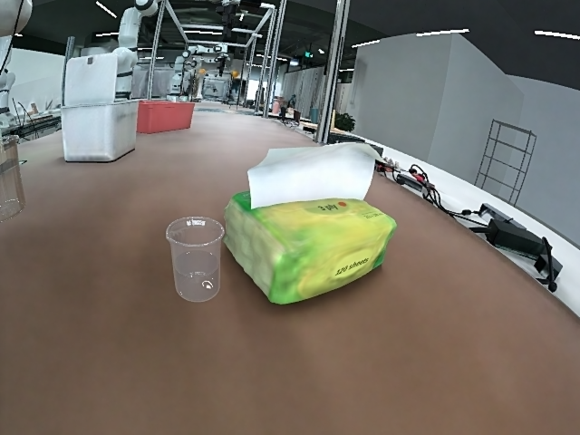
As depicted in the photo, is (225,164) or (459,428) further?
(225,164)

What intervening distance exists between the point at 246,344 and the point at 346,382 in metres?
0.064

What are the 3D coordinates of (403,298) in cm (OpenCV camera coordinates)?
(10.1, 7.2, 20.3)

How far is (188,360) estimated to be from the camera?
0.122m

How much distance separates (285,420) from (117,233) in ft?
0.738

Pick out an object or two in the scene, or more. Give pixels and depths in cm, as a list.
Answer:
- green tissue pack [277,249]: 15.7 cm
- red box [180,111]: 82.1 cm

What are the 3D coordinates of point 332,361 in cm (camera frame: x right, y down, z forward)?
(2.6, 8.9, 13.9)

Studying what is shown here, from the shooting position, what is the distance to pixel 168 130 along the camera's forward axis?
2.648 ft

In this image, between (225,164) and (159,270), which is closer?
(159,270)

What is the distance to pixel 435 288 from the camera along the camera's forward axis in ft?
0.724

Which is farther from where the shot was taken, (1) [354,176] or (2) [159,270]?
(1) [354,176]

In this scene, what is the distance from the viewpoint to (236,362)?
0.129 m

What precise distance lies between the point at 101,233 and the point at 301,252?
0.678 feet

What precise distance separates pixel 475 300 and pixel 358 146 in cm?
19.9

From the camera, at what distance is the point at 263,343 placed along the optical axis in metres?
0.144

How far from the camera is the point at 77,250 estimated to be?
17.7 cm

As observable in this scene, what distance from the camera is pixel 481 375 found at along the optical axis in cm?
12.4

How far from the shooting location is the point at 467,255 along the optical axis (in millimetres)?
299
